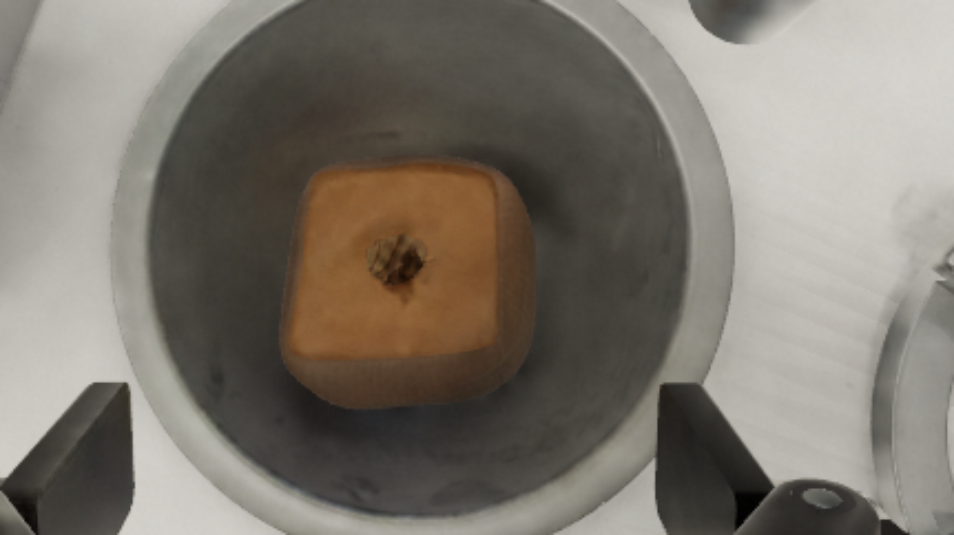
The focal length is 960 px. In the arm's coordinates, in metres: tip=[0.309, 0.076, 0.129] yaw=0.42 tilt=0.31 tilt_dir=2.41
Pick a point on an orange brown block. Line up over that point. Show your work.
Orange brown block: at (368, 286)
Where the gripper would land: (447, 363)
Error right in the image ≈ -0.021 m
Error up in the image ≈ 0.020 m
Image right, in the arm's axes = (cos(yaw), sin(yaw)) = (cos(0.42), sin(0.42)) = (0.913, 0.408)
Image up, in the arm's axes = (-sin(yaw), cos(yaw)) = (-0.408, 0.913)
Move = error right × image right + error up × image up = -0.021 × (0.913, 0.408) + 0.020 × (-0.408, 0.913) = (-0.027, 0.010) m
Target = tip + move = (0.309, 0.076) + (-0.027, 0.010) = (0.282, 0.086) m
Distance to move = √((-0.027)² + 0.010²) = 0.029 m
Already lined up (within 0.02 m)? 0.029 ≥ 0.02, so no
